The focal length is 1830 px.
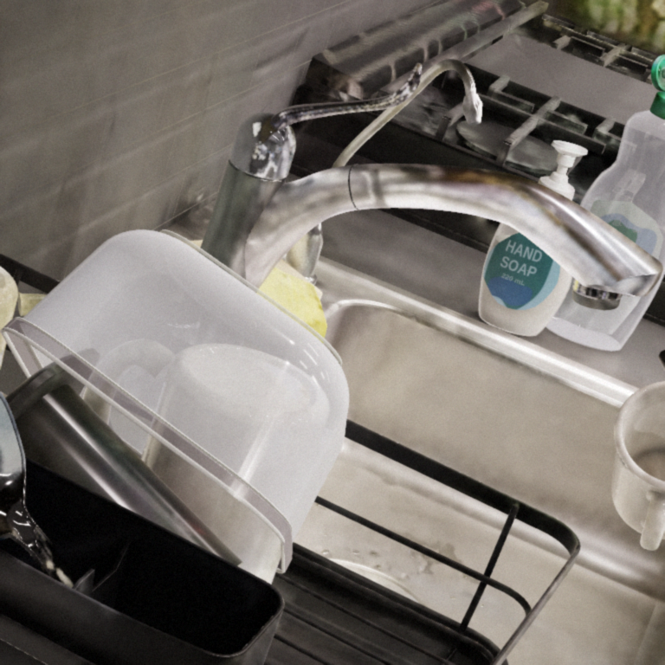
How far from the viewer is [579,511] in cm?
150.4

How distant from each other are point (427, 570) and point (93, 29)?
1.604 feet

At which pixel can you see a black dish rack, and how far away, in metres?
(493, 495), 0.960 metres

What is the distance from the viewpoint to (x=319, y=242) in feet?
4.84

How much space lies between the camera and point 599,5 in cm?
225.7

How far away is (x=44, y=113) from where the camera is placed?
117.7 centimetres

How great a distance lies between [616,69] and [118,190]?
1.03m

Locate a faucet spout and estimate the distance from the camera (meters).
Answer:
(603, 262), 1.161 meters

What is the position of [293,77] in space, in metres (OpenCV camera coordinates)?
(-0.036, -0.237, 1.701)

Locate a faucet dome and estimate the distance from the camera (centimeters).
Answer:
(258, 145), 122.0 centimeters

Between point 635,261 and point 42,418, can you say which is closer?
point 42,418

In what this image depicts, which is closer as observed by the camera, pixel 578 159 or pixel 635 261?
pixel 635 261

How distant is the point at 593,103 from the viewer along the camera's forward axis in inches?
76.42

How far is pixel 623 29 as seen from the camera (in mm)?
2261

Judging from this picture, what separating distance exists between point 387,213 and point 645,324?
0.26 metres

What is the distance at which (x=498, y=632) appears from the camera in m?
1.35

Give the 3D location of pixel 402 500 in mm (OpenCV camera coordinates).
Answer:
(57, 136, 1488)

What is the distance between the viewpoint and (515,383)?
4.893 feet

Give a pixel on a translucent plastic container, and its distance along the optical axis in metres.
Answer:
[186, 324], 0.853 metres

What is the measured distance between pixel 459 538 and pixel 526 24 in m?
1.09

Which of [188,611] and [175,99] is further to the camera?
[175,99]
